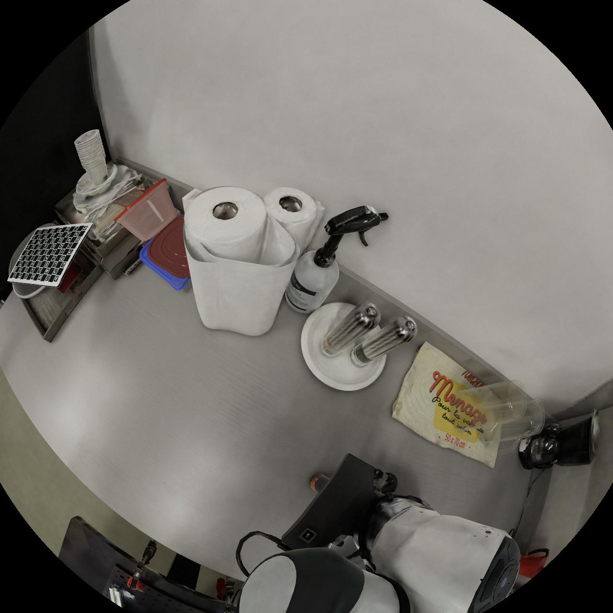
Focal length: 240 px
[INFO] the plastic container at (x=143, y=220) camera depth: 44.2 cm
[INFO] sensor-to-white paper towel roll at (x=238, y=305) distance: 43.0 cm
[INFO] proximity winner the point at (x=289, y=170) vs the point at (x=117, y=193): the point at (x=289, y=170)
[INFO] depth of the point at (x=352, y=115): 29.3 cm
[INFO] the point at (x=289, y=170) / the plastic container at (x=143, y=220) distance: 34.5 cm
[INFO] the spray bottle at (x=321, y=273) → the white paper towel roll at (x=238, y=305) length: 17.5 cm
[INFO] d(the point at (x=266, y=160), the point at (x=301, y=219)): 18.6 cm
[INFO] camera-to-spray bottle at (x=321, y=273) distance: 48.5 cm
